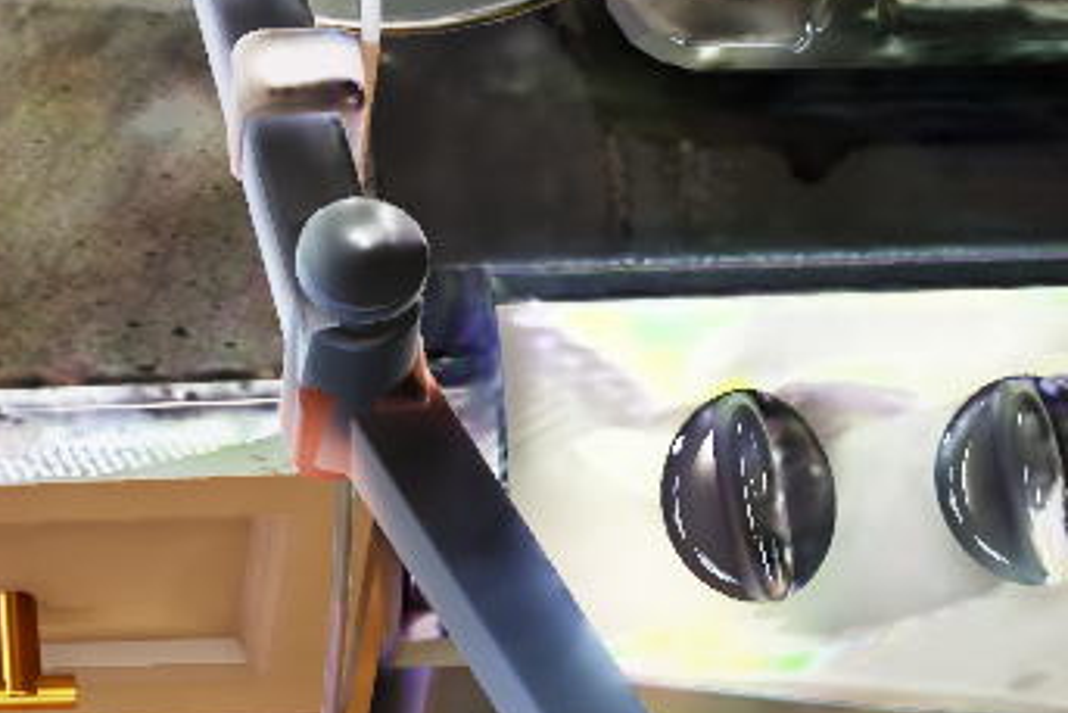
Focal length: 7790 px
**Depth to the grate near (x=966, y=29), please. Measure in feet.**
Roughly 6.8 feet.

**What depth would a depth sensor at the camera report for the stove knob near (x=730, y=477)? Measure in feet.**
Roughly 6.6 feet.

